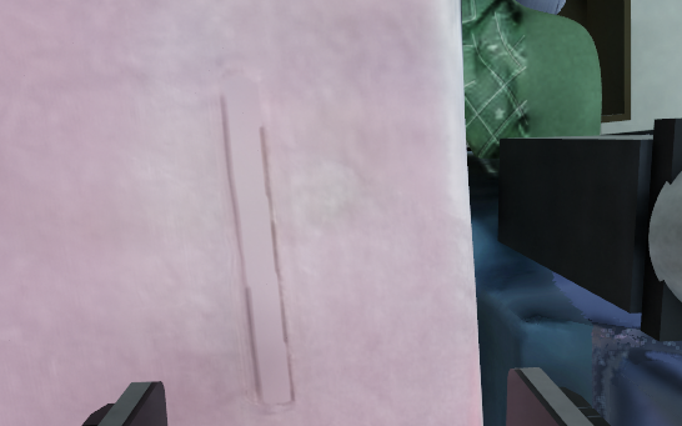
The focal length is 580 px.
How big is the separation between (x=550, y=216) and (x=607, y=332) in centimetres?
14.2

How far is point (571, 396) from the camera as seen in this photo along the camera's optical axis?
0.432 feet

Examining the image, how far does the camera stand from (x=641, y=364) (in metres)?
0.580

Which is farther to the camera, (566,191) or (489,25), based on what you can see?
(489,25)

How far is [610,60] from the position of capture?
3.194ft

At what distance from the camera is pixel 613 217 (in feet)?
1.612

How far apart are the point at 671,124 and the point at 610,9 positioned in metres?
0.629

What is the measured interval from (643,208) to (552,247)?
164 mm

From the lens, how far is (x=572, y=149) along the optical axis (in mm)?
566

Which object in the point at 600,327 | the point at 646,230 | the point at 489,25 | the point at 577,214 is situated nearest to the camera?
the point at 646,230

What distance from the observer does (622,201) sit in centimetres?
47.7

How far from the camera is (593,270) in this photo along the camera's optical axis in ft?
1.731

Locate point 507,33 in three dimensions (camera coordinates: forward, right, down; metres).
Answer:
(0.796, 0.227, -0.244)

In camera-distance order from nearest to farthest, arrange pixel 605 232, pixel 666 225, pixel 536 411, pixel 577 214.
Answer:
pixel 536 411 < pixel 666 225 < pixel 605 232 < pixel 577 214

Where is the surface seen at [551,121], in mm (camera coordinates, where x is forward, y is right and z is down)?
(811, 293, -126)

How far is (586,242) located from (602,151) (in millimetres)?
88

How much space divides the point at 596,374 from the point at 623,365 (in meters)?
0.044

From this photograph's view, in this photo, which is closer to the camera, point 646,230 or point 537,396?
point 537,396

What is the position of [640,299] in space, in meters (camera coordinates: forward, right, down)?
(0.468, 0.243, 0.070)

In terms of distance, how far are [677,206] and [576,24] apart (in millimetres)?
479

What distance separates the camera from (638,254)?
46.3 centimetres

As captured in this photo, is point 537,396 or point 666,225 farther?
point 666,225

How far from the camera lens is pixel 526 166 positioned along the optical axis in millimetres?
686
